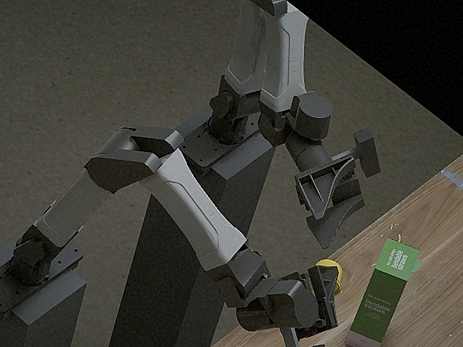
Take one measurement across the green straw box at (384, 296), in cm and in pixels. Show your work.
Real size ≈ 5.6 cm
Endpoints: (366, 289), (398, 303)
Size in pixels = √((398 - 366)² + (303 - 289)²) = 35 px
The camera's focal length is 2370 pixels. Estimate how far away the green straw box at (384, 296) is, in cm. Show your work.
Distance = focal length · real size / size in pixels = 2370 · 5.6 / 35 = 379.2 cm
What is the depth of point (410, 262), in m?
3.80
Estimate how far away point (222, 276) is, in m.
3.58
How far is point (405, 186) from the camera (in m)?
5.41
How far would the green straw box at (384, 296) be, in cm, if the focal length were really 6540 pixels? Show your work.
Distance = focal length · real size / size in pixels = 6540 · 5.6 / 35 = 1046.4 cm
